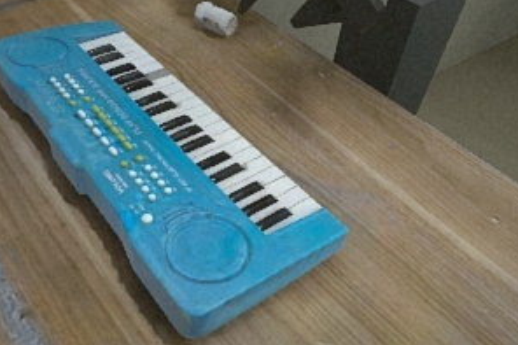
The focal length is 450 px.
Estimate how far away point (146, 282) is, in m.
0.343
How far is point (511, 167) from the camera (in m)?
1.730
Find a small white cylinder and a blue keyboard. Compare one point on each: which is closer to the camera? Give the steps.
Small white cylinder: at (205, 11), depth ≈ 61.1 cm
Blue keyboard: at (160, 200), depth ≈ 36.6 cm
Compare the depths: 36.6 < 61.1
Answer: blue keyboard
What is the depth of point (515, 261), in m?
0.395
